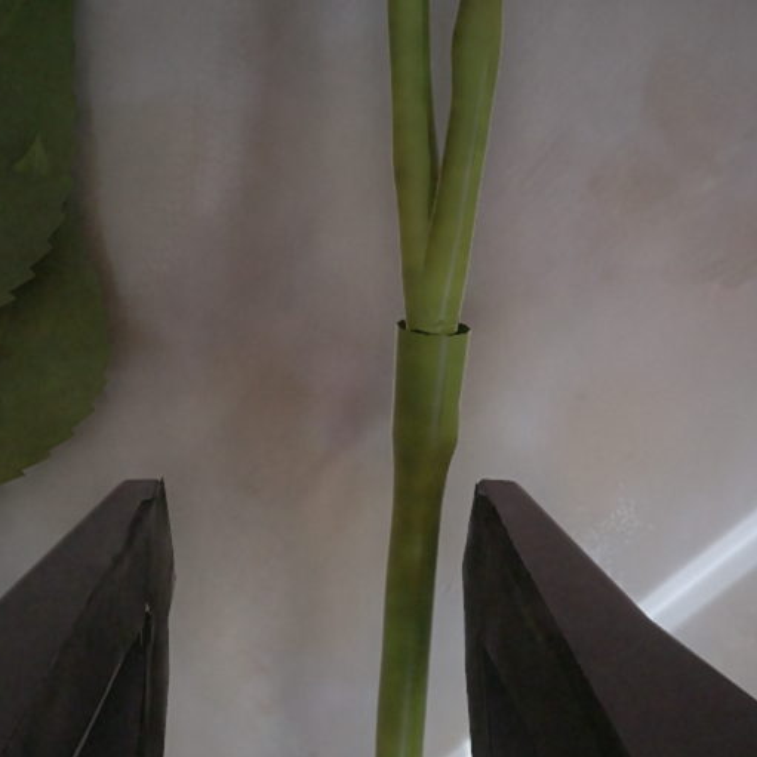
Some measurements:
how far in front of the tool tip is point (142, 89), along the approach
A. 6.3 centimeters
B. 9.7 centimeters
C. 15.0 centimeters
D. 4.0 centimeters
D. 4.0 centimeters
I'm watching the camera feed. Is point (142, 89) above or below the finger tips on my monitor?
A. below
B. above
B. above
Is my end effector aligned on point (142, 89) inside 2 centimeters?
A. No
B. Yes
A. No
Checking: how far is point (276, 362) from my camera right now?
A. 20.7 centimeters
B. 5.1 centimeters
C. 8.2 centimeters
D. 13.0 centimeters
D. 13.0 centimeters
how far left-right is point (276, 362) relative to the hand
Left 0.6 centimeters.
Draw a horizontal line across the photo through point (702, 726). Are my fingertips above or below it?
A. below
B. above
B. above
